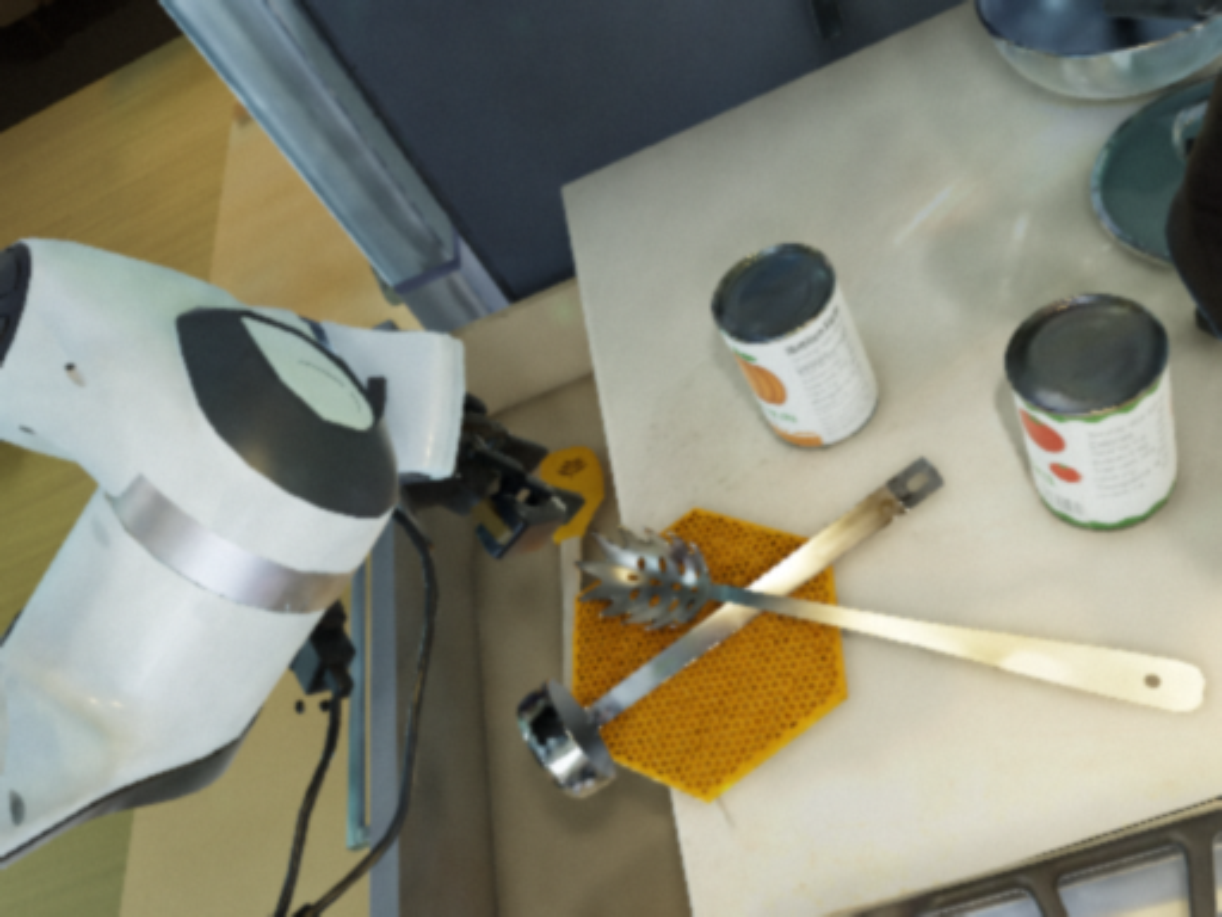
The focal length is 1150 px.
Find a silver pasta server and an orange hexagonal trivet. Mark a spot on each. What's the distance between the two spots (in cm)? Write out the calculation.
Silver pasta server: at (1177, 696), depth ≈ 56.5 cm
Orange hexagonal trivet: at (805, 674), depth ≈ 65.1 cm
Difference in the image plane ≈ 16.8 cm
Depth difference = 65.1 - 56.5 = 8.6 cm
Straight-line distance = √(difference in the image plane² + depth difference²) = √(16.8² + 8.6²) = 18.9 cm
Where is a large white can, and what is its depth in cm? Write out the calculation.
Location: (793, 316)
Edges: (757, 251), (832, 446)
Apparent span = √((832 - 757)² + (446 - 251)²) = 209 px
True span ≈ 13.3 cm
Depth = focal length · true span / apparent span = 1150 · 13.3 / 209 = 73.2 cm
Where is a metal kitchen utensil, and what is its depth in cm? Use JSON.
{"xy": [552, 715], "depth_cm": 62.6}
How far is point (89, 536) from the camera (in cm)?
40.8
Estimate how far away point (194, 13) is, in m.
0.88
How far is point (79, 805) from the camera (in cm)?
38.3
